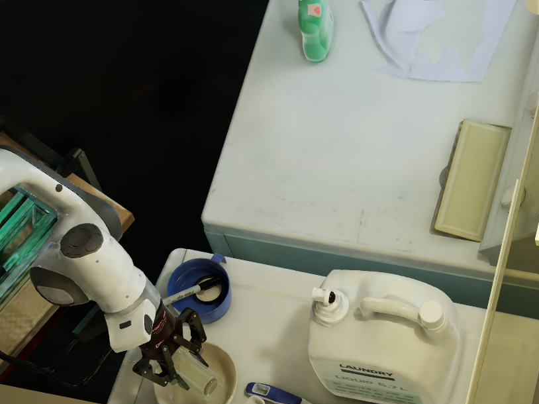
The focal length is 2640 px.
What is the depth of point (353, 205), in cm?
456.1
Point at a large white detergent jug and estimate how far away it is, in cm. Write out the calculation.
Location: (385, 353)
Endpoints: (308, 324), (460, 352)
Apparent span = √((460 - 308)² + (352 - 324)²) = 155 px
Real span ≈ 25.0 cm
Distance from the camera = focal length · real span / apparent span = 2640 · 25.0 / 155 = 425.8 cm
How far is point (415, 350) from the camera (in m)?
4.12
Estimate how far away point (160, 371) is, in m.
4.34
